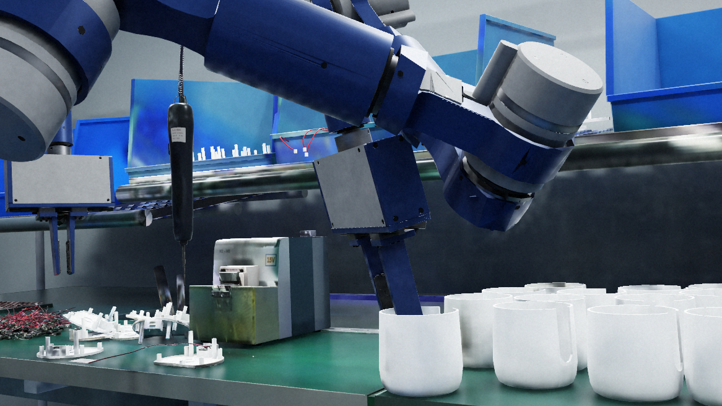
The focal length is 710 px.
<question>How far is the white housing at 408,364 located from the screw feeder machine at 295,268?</question>
<answer>About 1.4 ft.</answer>
<question>Which of the screw feeder machine at 295,268 or the surface at 464,388 is the shorter distance from the camera?</question>
<answer>The surface at 464,388.</answer>
<question>Which is closest to the camera between the surface at 343,300 and the white housing at 408,364?</question>
<answer>The white housing at 408,364.</answer>
<question>What is the distance between the camera and the surface at 629,171?</question>
<answer>About 5.5 ft.</answer>
<question>What's the distance from my viewpoint to the surface at 161,88?</question>
<answer>About 4.8 ft.</answer>
<question>Work out how far the surface at 670,166 is from the camera's viewpoint.</question>
<answer>About 5.3 ft.</answer>
